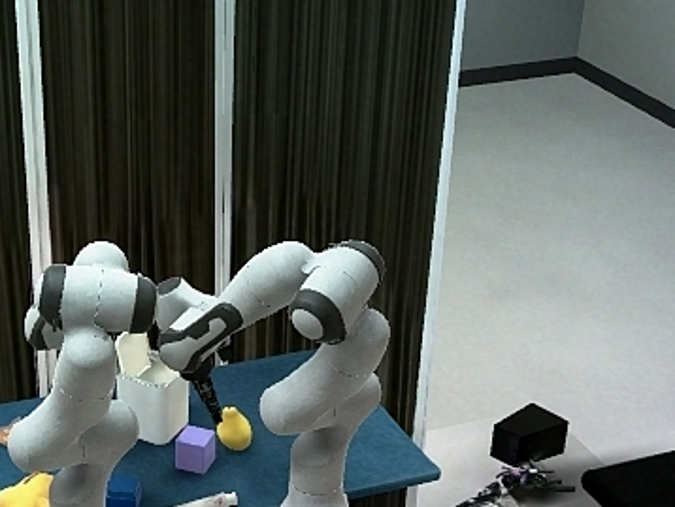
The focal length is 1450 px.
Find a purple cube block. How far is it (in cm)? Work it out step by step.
Pixel: (193, 445)
Edge pixels: (195, 425), (195, 473)
Apparent size = 473 − 425 = 48 px
True size ≈ 10.6 cm
Distance = focal length × true size / apparent size = 1450 × 10.6 / 48 = 320.2 cm
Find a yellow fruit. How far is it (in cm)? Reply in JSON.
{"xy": [232, 436], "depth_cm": 328.8}
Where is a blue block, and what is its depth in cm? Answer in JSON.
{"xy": [123, 490], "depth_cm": 308.8}
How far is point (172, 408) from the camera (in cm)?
330.6
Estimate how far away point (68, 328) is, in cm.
253.1
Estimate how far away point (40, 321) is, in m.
2.833
